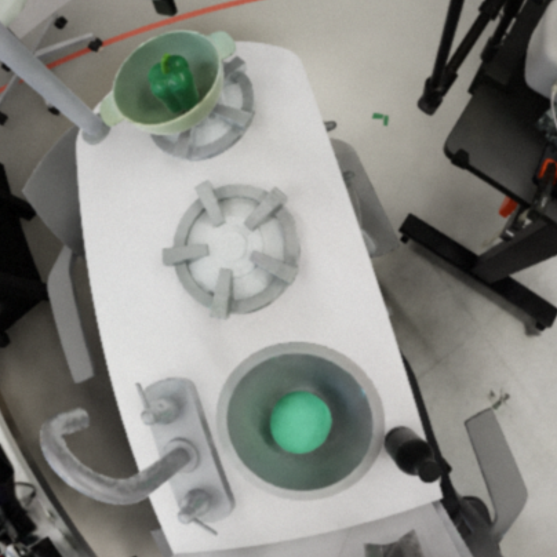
1. Estimate depth: the black bottle at (412, 448).
1) 29 cm
2) 19 cm
3) 44 cm
4) 13 cm
1)
2. Is it more than 10 cm from the camera to the tap spout at (59, 421)?
1) No
2) Yes
2)
3. I'm wondering how far the tap knob at (160, 410) is from the black bottle at (412, 448).
1) 15 cm
2) 22 cm
2)
4. Work out how far the tap knob at (160, 410) is from the camera's viewpoint.
1) 21 cm
2) 35 cm
2)
5. Q: distance between the tap spout at (59, 421) and the spot at (82, 399)?
1) 124 cm
2) 70 cm
1)
